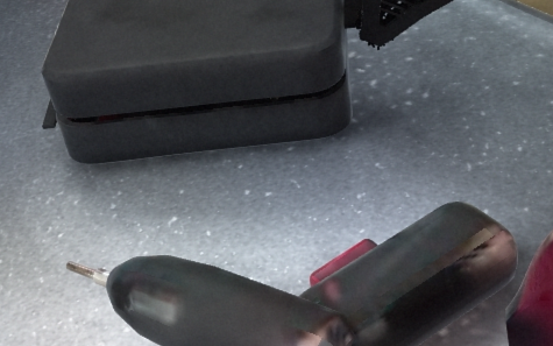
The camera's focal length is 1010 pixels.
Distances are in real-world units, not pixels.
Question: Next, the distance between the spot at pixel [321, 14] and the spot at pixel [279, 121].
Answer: 6.4 centimeters

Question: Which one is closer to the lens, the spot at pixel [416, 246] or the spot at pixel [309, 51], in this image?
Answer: the spot at pixel [416, 246]

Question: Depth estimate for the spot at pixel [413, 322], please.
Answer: 43.4 centimeters

